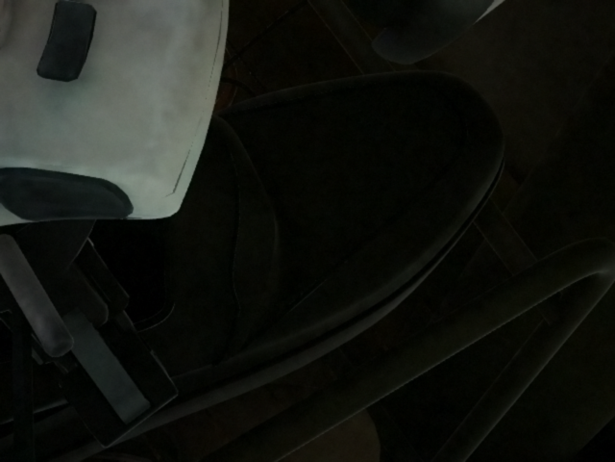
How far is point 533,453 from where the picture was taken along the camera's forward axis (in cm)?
110.7

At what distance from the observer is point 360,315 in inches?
25.24

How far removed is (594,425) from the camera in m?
1.08

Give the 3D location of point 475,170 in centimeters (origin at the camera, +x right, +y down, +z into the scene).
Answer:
(6.8, -2.4, 65.7)

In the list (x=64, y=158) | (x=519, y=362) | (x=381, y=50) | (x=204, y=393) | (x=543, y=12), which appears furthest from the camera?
(x=543, y=12)

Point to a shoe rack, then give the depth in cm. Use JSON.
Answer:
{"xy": [366, 390], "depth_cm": 56.0}

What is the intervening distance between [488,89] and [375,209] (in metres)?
0.49

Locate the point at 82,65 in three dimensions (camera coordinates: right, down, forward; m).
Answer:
(-0.052, -0.038, 0.373)

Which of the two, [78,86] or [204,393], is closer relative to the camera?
[78,86]

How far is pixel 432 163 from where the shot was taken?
647 mm

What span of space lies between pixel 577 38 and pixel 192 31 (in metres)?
0.66

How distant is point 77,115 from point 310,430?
0.694 feet

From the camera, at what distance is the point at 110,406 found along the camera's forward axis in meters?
0.48

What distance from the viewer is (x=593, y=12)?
98.5 centimetres

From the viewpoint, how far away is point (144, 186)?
365 mm

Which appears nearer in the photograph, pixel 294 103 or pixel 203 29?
pixel 203 29

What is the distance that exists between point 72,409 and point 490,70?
1.953ft

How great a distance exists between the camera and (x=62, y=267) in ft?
1.46
